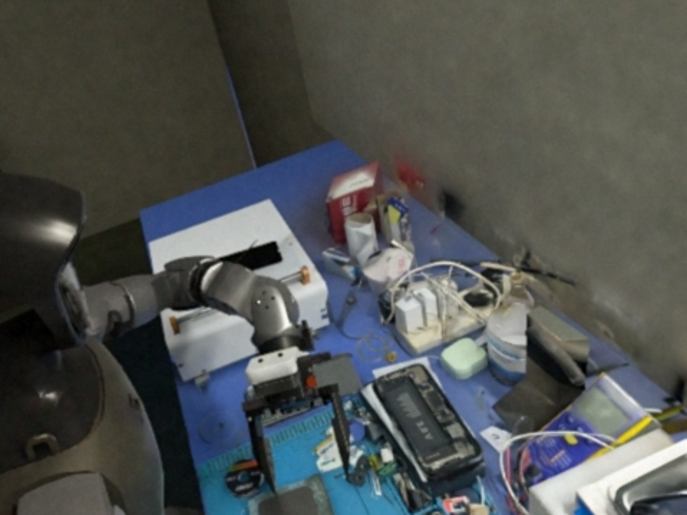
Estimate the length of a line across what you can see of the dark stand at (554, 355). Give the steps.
Actual size ≈ 7.5 cm
Edges: (526, 355), (588, 355)
Size in the image = 588 - 526 = 62 px
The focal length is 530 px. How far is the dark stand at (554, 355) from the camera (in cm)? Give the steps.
Depth = focal length · actual size / size in the image = 530 · 7.5 / 62 = 64.1 cm
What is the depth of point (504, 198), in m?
0.865
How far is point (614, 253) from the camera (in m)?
0.675
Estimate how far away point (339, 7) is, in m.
1.220
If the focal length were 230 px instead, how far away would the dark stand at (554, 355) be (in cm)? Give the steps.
Depth = focal length · actual size / size in the image = 230 · 7.5 / 62 = 27.8 cm
